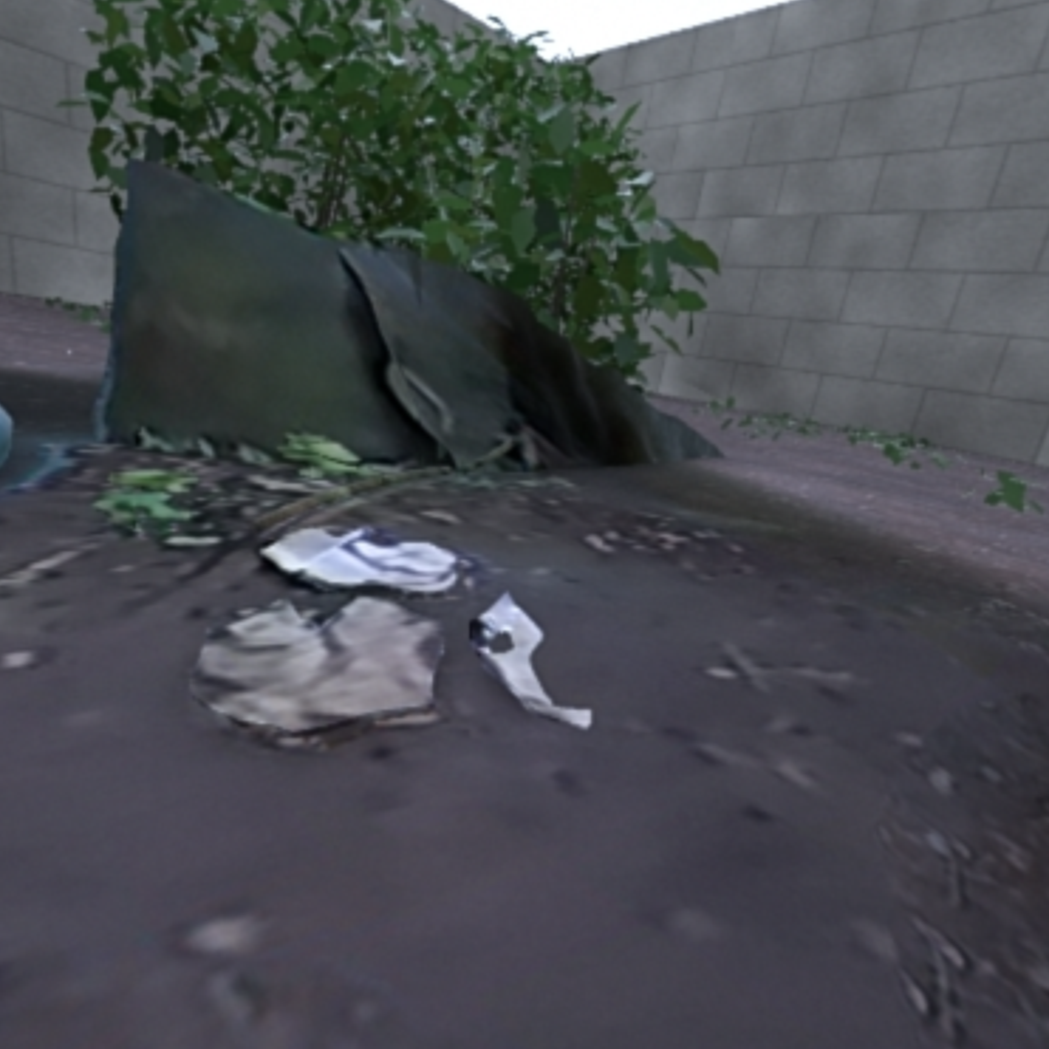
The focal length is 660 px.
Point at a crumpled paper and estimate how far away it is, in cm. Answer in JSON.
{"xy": [286, 682], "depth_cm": 18.8}
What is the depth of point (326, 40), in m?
1.279
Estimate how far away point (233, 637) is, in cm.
20.3
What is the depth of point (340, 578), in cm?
25.5
